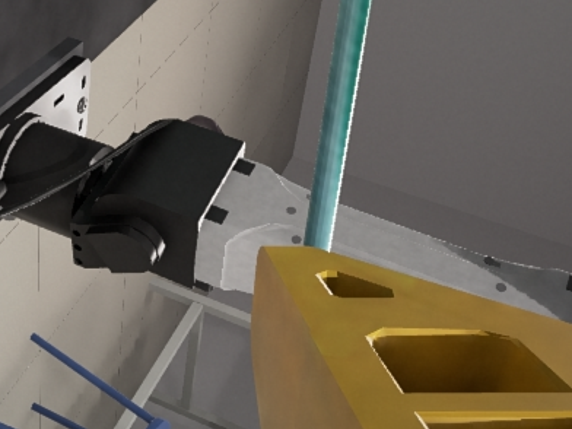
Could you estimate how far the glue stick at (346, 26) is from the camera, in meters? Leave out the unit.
0.242
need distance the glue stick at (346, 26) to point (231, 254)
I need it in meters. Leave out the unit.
0.312
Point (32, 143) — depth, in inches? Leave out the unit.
22.9
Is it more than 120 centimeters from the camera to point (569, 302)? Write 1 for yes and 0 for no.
0
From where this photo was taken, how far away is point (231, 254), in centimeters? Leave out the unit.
54.3
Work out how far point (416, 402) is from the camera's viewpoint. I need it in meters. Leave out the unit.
0.068
